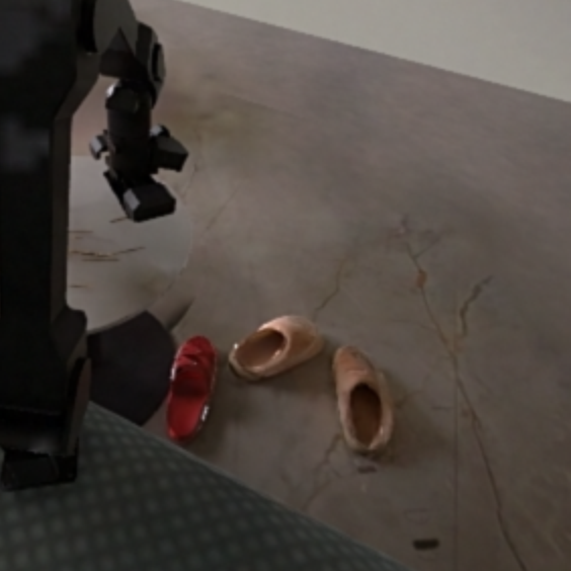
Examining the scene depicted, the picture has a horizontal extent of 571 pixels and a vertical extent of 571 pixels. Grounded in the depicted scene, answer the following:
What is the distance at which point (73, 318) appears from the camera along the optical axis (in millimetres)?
315

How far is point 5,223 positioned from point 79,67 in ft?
0.373

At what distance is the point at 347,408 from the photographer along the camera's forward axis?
959 millimetres

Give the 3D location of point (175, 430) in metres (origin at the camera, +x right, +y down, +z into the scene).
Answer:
(-0.232, 0.284, 0.851)

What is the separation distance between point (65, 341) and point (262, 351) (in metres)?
0.748

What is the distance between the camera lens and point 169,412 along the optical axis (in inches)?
34.14

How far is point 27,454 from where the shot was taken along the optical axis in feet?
1.050

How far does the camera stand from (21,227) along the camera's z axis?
0.805 feet

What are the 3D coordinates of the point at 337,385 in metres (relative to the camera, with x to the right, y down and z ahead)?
(0.099, 0.215, 1.009)

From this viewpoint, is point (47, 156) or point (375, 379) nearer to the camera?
point (47, 156)

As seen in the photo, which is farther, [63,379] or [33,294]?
[63,379]

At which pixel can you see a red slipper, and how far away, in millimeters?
(181, 405), 889 millimeters

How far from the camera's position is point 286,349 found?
99.6 cm

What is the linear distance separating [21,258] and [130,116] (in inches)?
11.01

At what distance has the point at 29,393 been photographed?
29.2cm

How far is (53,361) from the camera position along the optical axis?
0.945 ft

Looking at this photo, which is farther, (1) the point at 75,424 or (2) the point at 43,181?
(1) the point at 75,424

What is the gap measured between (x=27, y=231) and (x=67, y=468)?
0.236 meters

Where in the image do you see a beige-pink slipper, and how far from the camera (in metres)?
(288, 335), 1.009 metres
